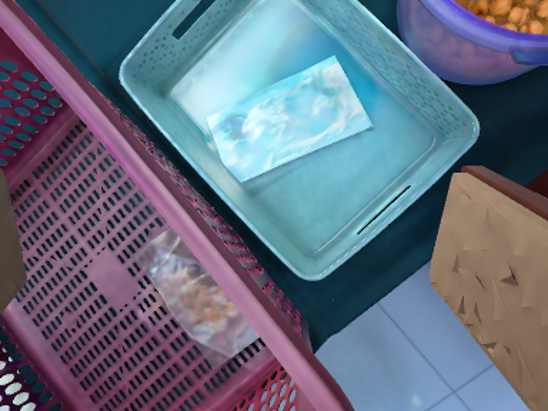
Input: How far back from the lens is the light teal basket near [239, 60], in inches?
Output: About 19.7 in
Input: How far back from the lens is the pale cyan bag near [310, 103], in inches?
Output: About 19.0 in
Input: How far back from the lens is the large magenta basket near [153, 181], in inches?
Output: About 8.9 in
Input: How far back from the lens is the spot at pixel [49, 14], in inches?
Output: About 22.0 in
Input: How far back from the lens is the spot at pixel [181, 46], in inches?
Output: About 19.0 in
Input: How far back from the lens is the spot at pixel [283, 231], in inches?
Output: About 18.9 in
